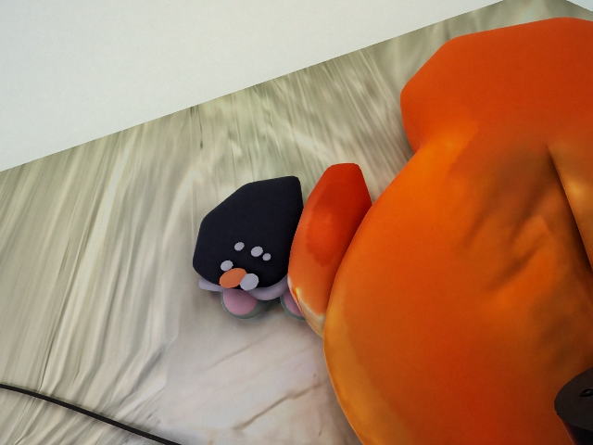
(1) Find the depth of the spot at (126, 330).
Solution: about 40.9 cm
(2) Given the black cord at (157, 438) and the spot at (401, 433), return the one closer to the camera.
Solution: the spot at (401, 433)
(3) What's the range from the camera to the spot at (288, 308)?
Solution: about 36.7 cm
(4) For the log: distance between the black cord at (157, 438) and the spot at (123, 152)?
Solution: about 41.2 cm
(5) Distance of the spot at (56, 409) from the lens?
Solution: about 37.1 cm
(6) What distance separates the spot at (314, 419) from the camera?
Solution: about 32.5 cm
(7) How far into the scene is the spot at (263, 256), counting from the camera?
Solution: about 37.3 cm
(8) depth of the spot at (123, 152)
Solution: about 60.3 cm
